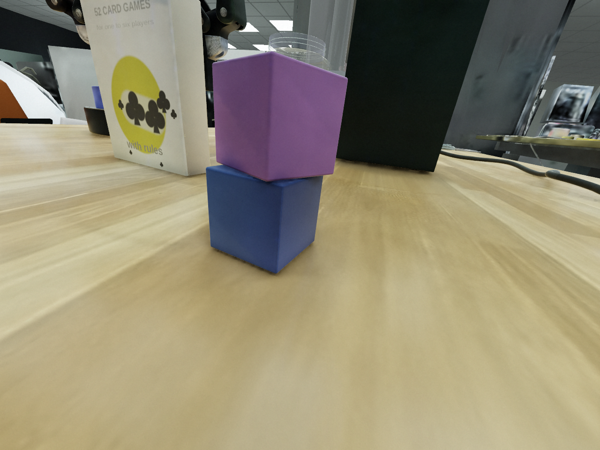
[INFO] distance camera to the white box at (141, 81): 144 millimeters
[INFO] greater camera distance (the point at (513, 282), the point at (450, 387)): the point at (513, 282)
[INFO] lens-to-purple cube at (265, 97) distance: 48 millimeters
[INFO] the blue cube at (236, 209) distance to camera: 64 millimeters
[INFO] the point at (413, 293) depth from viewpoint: 64 millimeters
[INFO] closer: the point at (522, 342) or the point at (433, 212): the point at (522, 342)
